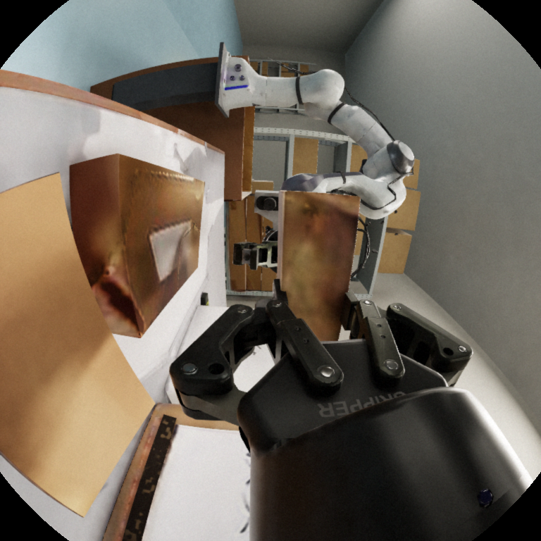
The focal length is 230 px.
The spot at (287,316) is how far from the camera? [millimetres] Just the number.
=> 111
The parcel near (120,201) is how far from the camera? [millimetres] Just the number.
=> 144
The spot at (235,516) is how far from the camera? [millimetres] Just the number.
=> 145
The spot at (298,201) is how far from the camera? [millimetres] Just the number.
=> 124
